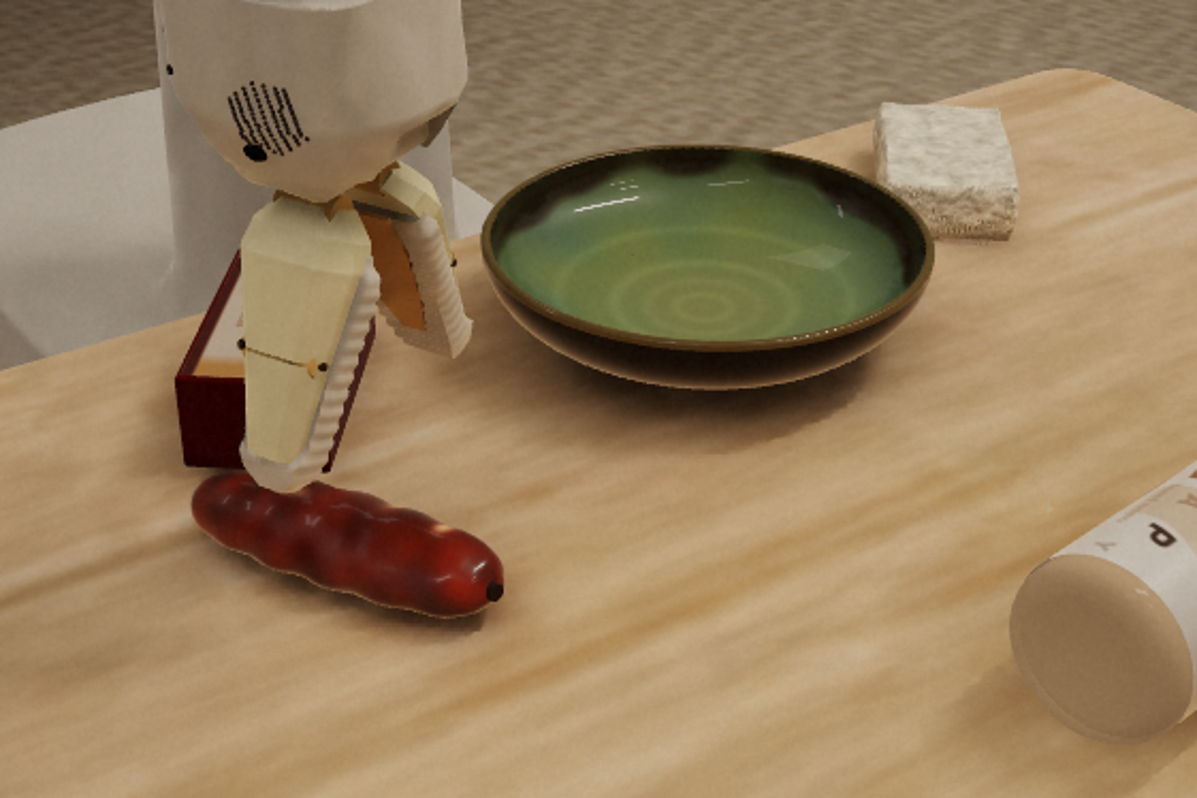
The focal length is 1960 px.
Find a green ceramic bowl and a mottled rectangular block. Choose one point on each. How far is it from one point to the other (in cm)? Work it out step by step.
Green ceramic bowl: at (630, 250), depth ≈ 92.8 cm
Mottled rectangular block: at (974, 201), depth ≈ 96.5 cm
Difference in the image plane ≈ 17.3 cm
Depth difference = 96.5 - 92.8 = 3.7 cm
Total distance = √(difference in the image plane² + depth difference²) = √(17.3² + 3.7²) = 17.7 cm
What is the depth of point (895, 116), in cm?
103.5
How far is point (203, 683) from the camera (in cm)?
67.9
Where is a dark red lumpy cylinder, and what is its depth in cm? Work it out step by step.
Position in the image: (276, 536)
Opposite edges: (333, 590), (363, 492)
Size in pixels = √((363 - 333)² + (590 - 492)²) = 102 px
Real size ≈ 3.9 cm
Depth = focal length · real size / size in pixels = 1960 · 3.9 / 102 = 74.9 cm
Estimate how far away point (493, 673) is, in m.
0.69
